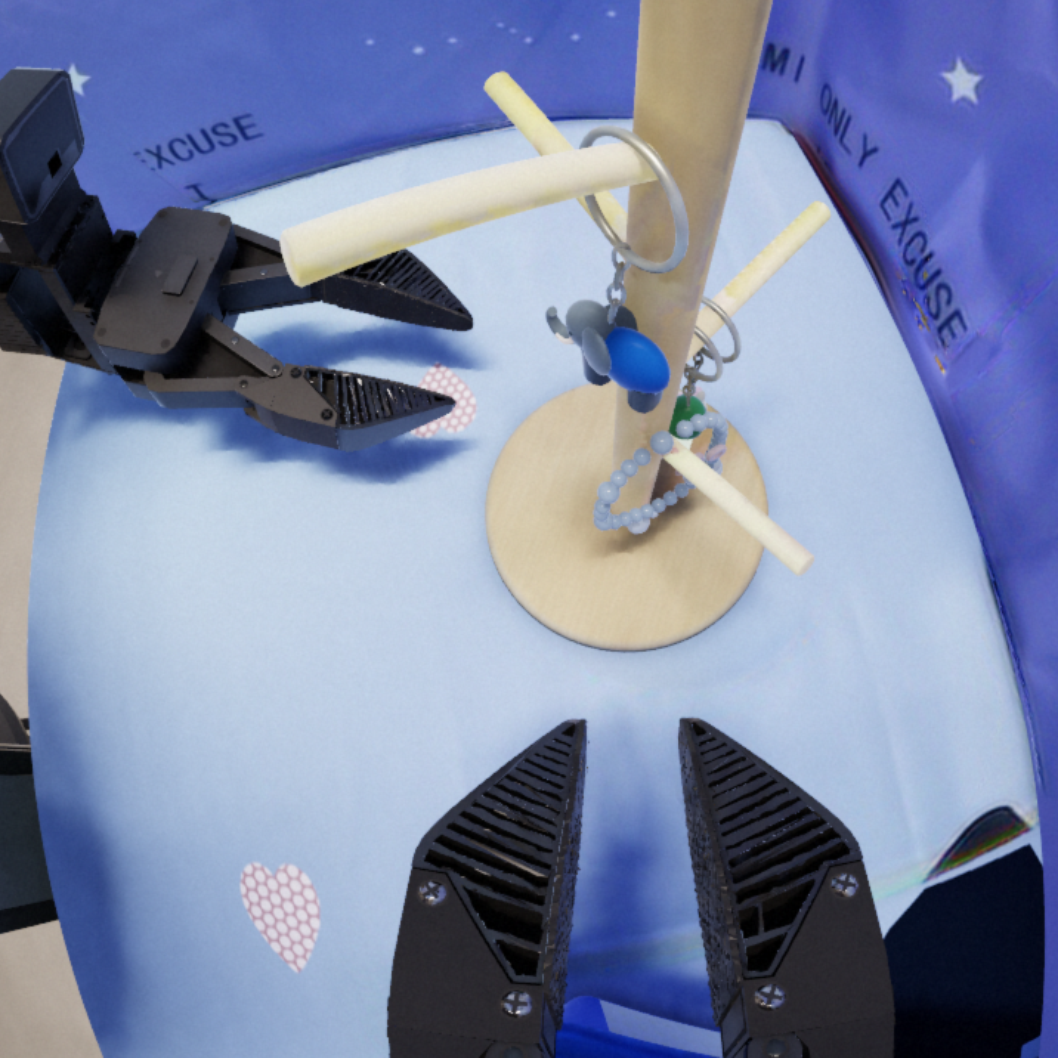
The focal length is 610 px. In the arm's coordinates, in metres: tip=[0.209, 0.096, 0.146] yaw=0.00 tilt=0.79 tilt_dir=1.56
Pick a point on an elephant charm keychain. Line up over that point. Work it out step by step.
Elephant charm keychain: pixel (587, 319)
Going straight down, the gripper lands at: (620, 713)
Offset right in the image ≈ -0.011 m
Offset up in the image ≈ 0.089 m
Image right, in the arm's axes = (cos(yaw), sin(yaw)) = (cos(0.00), sin(0.00)) = (1.000, 0.000)
Image up, in the arm's axes = (-sin(yaw), cos(yaw)) = (0.000, 1.000)
Move = offset right × image right + offset up × image up = -0.011 × (1.000, 0.000) + 0.089 × (0.000, 1.000) = (-0.011, 0.089) m
Goal = tip + move = (0.209, 0.096) + (-0.011, 0.089) = (0.198, 0.185) m
Distance to move = √((-0.011)² + 0.089²) = 0.090 m
Already lined up (within 0.02 m)? 0.090 ≥ 0.02, so no
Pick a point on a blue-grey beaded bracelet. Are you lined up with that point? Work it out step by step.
Blue-grey beaded bracelet: pixel (639, 520)
Going straight down, the gripper lands at: (620, 713)
Offset right in the image ≈ 0.007 m
Offset up in the image ≈ 0.077 m
Image right, in the arm's axes = (cos(yaw), sin(yaw)) = (cos(0.00), sin(0.00)) = (1.000, 0.000)
Image up, in the arm's axes = (-sin(yaw), cos(yaw)) = (0.000, 1.000)
Move = offset right × image right + offset up × image up = 0.007 × (1.000, 0.000) + 0.077 × (0.000, 1.000) = (0.007, 0.077) m
Goal = tip + move = (0.209, 0.096) + (0.007, 0.077) = (0.216, 0.173) m
Distance to move = √(0.007² + 0.077²) = 0.077 m
Lined up (within 0.02 m)? 0.077 ≥ 0.02, so no
